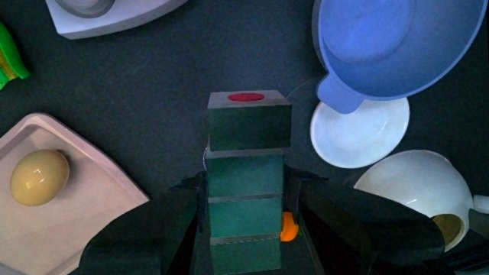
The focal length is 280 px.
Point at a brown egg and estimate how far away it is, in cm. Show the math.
Position in the image: (29, 173)
Edge pixels: (21, 159), (56, 195)
Span in pixels = sqrt((56 - 21)^2 + (195 - 159)^2) = 50 px
True span: about 4.4 cm
Distance from the camera = focal length * true span / span in pixels = 280 * 4.4 / 50 = 24.6 cm
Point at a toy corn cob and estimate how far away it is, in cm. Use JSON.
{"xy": [8, 46], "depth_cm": 21.2}
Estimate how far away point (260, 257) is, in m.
0.144
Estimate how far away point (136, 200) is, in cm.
29.4
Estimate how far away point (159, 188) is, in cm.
30.5
